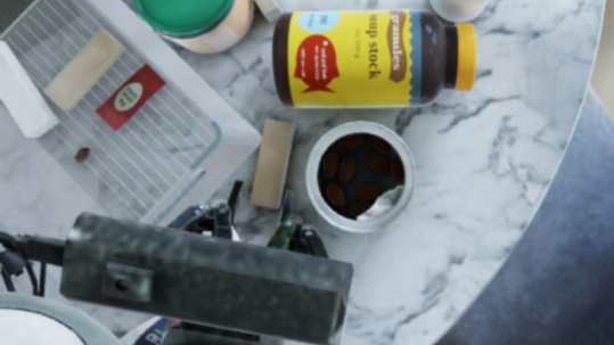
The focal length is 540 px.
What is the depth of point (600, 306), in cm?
71.5
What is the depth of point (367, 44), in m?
0.413
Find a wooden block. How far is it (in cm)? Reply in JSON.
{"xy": [262, 196], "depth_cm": 47.1}
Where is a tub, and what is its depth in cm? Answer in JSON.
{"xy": [399, 200], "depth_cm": 42.0}
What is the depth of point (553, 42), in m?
0.488
